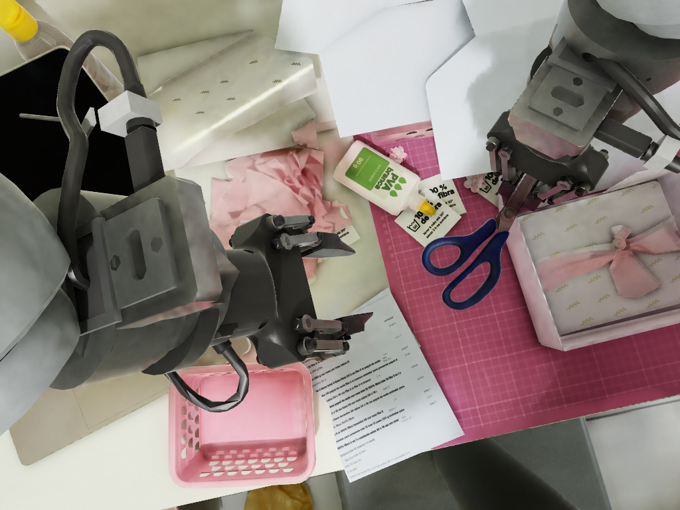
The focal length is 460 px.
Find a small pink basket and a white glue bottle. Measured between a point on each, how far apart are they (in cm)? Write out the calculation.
Small pink basket: pixel (278, 390), depth ≈ 57.0 cm
White glue bottle: pixel (360, 176), depth ≈ 58.1 cm
Difference in the image plane ≈ 28.3 cm
Depth difference = 58.1 − 57.0 = 1.1 cm
Straight-line distance = √(difference in the image plane² + depth difference²) = √(28.3² + 1.1²) = 28.3 cm
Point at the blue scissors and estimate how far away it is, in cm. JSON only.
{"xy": [503, 234], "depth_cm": 47.1}
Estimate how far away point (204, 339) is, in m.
0.203
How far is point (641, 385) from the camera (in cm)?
55.1
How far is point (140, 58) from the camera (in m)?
0.595
